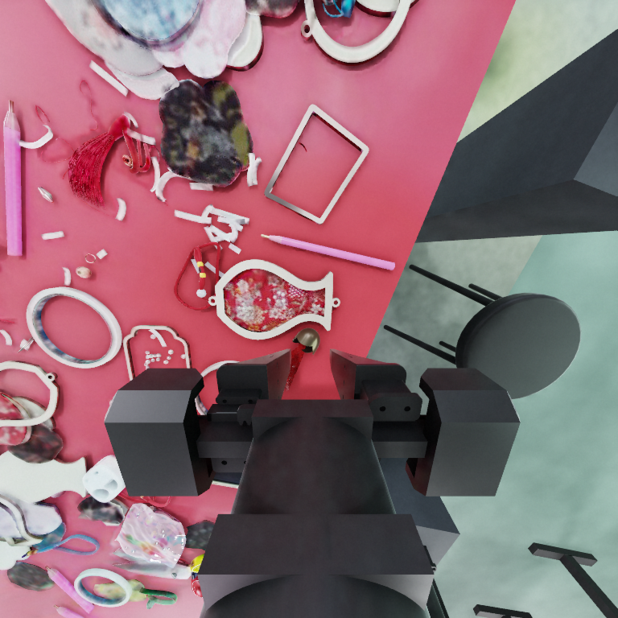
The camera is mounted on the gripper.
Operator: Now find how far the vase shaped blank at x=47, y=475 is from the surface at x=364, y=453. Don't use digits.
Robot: Forty-five centimetres
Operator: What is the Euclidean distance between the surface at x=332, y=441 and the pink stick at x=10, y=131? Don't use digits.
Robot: Thirty-three centimetres
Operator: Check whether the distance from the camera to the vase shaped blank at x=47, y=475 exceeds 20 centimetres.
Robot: Yep
